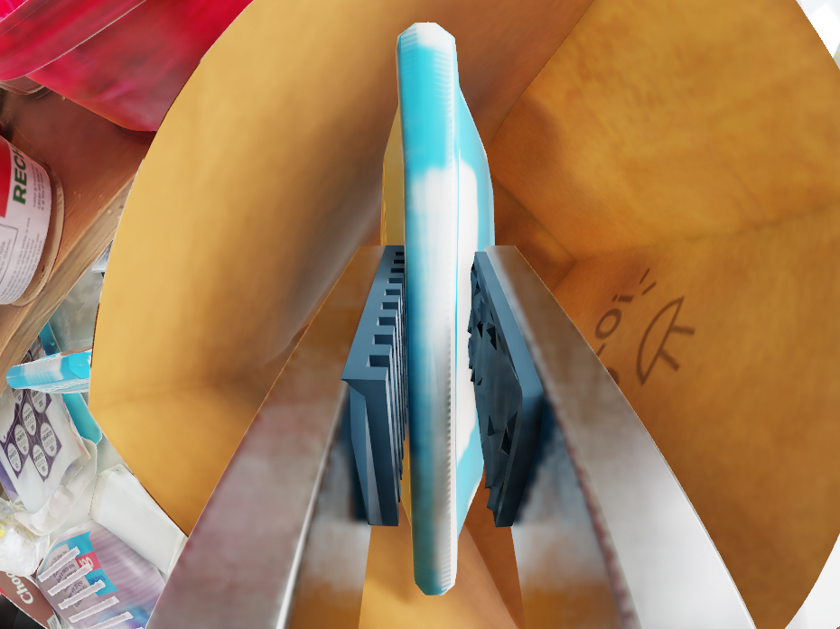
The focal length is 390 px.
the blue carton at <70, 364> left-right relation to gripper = left
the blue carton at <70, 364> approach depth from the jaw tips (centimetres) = 7
